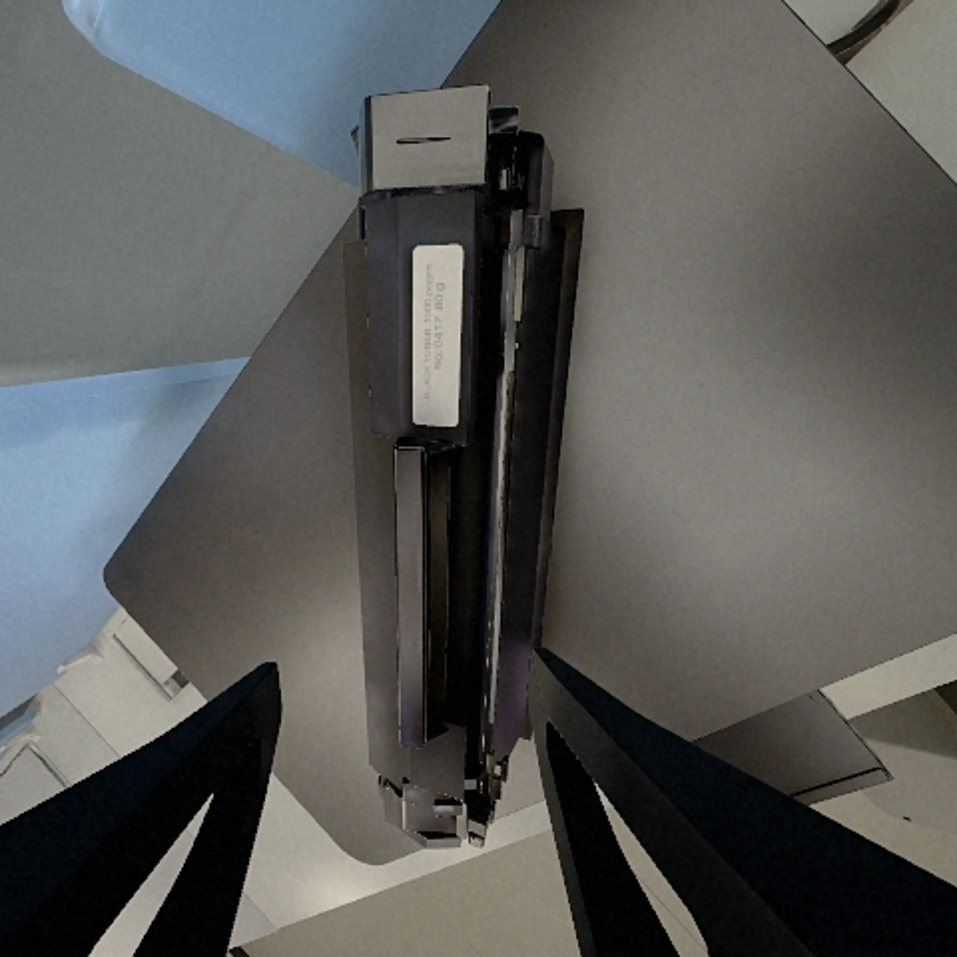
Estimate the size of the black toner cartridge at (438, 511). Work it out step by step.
Physical span ≈ 25.7 cm
Opposite edges: (410, 838), (475, 84)
Span in pixels = √((475 − 410)² + (838 − 84)²) = 757 px
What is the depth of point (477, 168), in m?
0.13
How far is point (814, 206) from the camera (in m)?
0.15
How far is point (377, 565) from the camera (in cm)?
17.5
